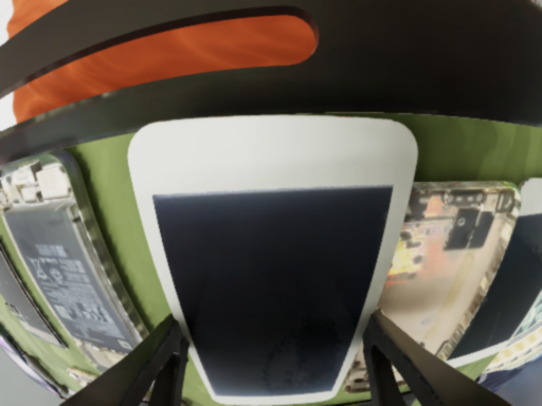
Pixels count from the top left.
**How far apart are the jaw tips and the open dark phone at pixel column 78, row 302 in meters?**
0.102 m

